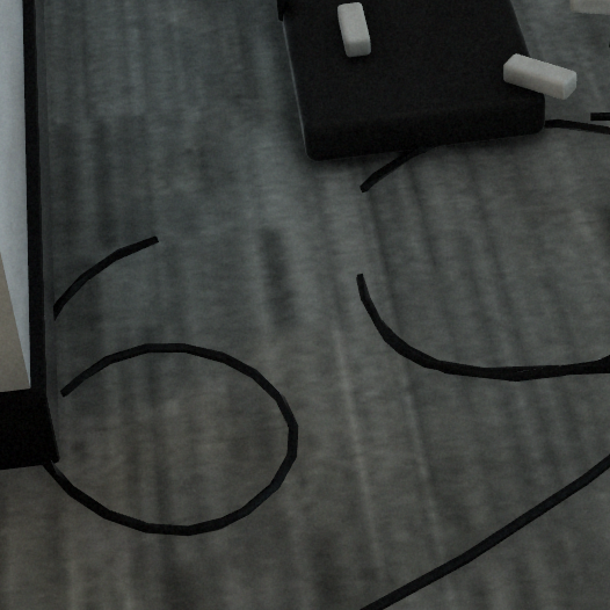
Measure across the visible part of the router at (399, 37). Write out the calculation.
Real size ≈ 15.0 cm
Edges: (287, 52), (519, 23)
Size in the image = √((519 − 287)² + (52 − 23)²) = 234 px
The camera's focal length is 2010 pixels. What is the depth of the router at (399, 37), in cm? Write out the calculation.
Depth = focal length × real size ÷ size in the image = 2010 × 15.0 ÷ 234 = 128.8 cm
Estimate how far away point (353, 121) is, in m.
1.233
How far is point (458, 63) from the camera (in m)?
1.263
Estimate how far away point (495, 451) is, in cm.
105.5
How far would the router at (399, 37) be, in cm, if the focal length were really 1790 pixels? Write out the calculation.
Depth = focal length × real size ÷ size in the image = 1790 × 15.0 ÷ 234 = 114.7 cm
